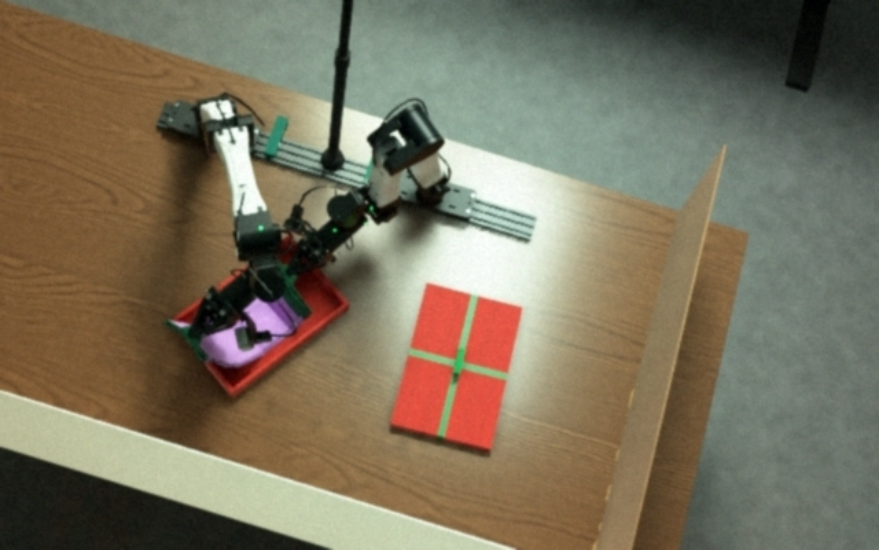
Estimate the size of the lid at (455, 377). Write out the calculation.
Actual size ≈ 32.6 cm
Opposite edges: (440, 438), (476, 295)
Size in the image = sqrt((476 - 440)^2 + (438 - 295)^2) = 147 px
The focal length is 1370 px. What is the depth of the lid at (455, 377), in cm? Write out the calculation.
Distance = focal length * actual size / size in the image = 1370 * 32.6 / 147 = 303.8 cm
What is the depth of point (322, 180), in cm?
305.4
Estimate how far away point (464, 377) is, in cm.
290.7
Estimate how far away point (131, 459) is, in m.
2.415
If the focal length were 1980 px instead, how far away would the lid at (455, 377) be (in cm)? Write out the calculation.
Distance = focal length * actual size / size in the image = 1980 * 32.6 / 147 = 439.1 cm
